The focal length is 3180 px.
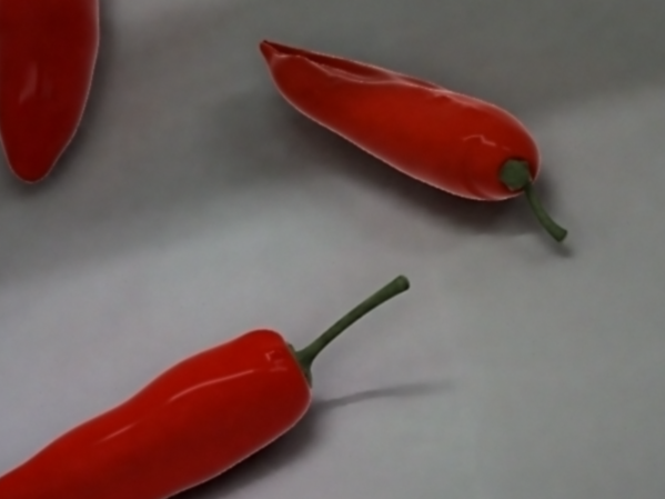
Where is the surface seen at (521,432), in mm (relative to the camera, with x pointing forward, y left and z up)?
(1067, -63, -61)

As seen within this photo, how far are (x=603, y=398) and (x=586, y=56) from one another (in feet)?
0.547

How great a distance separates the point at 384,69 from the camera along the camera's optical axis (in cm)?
117.4

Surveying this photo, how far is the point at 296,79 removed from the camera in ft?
3.819

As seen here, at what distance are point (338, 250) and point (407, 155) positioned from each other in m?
0.046

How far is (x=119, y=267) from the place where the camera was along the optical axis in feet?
3.840

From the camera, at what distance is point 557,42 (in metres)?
1.190

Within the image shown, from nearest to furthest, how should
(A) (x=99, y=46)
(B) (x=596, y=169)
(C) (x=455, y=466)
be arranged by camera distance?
1. (C) (x=455, y=466)
2. (B) (x=596, y=169)
3. (A) (x=99, y=46)

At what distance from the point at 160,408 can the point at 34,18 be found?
0.221 meters

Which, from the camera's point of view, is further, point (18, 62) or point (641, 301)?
point (18, 62)

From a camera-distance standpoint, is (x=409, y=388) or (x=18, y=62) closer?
(x=409, y=388)

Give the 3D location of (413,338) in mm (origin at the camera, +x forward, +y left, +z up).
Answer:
(1108, -28, -31)

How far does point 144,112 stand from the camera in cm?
122.4

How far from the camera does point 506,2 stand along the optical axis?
1.213 meters

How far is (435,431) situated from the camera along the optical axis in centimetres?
107.7

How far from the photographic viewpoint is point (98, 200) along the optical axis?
3.929 feet

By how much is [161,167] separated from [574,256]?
0.176 m
